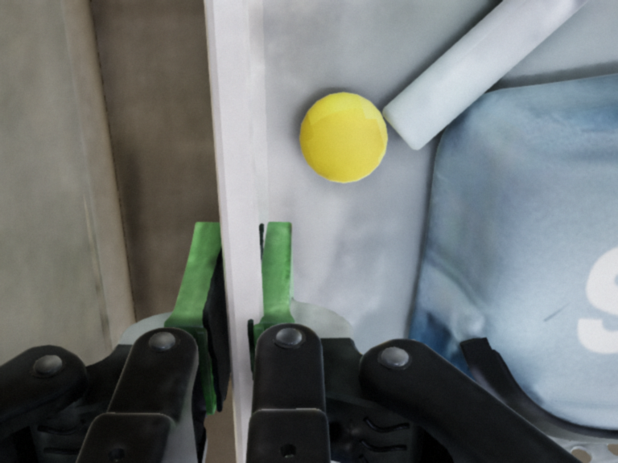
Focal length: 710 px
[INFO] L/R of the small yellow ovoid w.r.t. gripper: Right.
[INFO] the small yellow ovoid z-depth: 18.2 centimetres.
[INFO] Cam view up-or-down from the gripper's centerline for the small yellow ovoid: Up.
